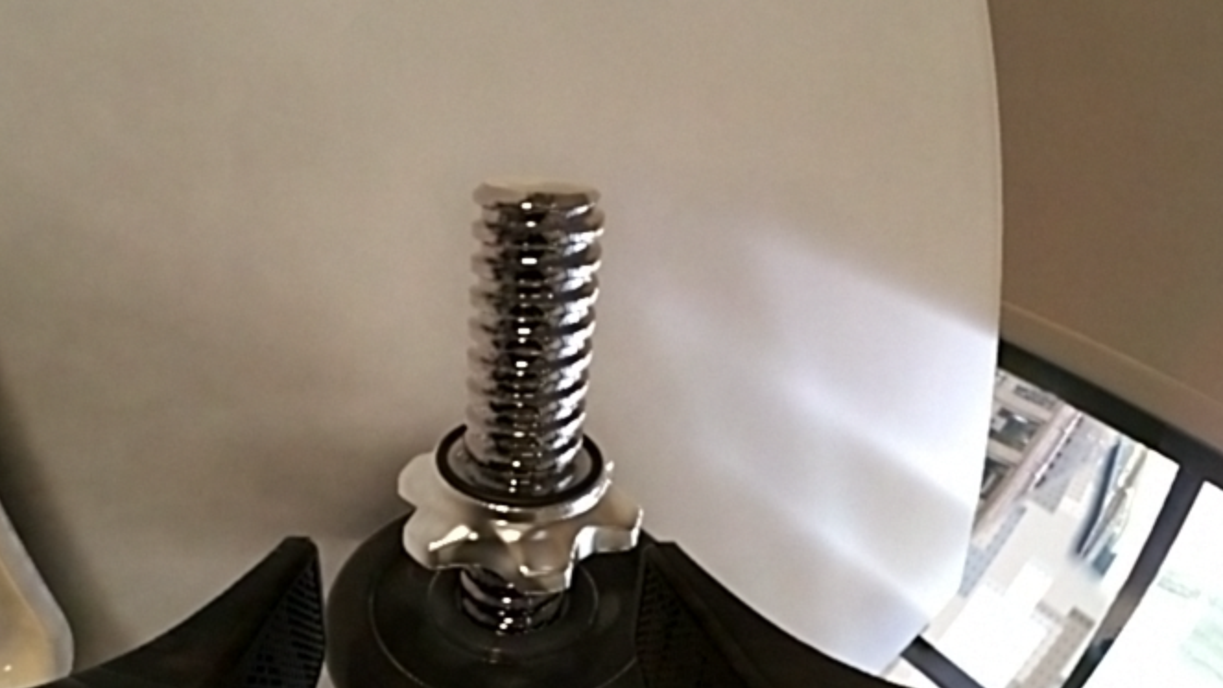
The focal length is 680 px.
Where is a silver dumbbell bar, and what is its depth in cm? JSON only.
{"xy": [511, 266], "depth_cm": 11.4}
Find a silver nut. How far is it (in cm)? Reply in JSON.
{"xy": [445, 498], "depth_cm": 13.2}
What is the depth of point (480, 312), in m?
0.124
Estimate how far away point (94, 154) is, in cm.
12.0
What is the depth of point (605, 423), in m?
0.213
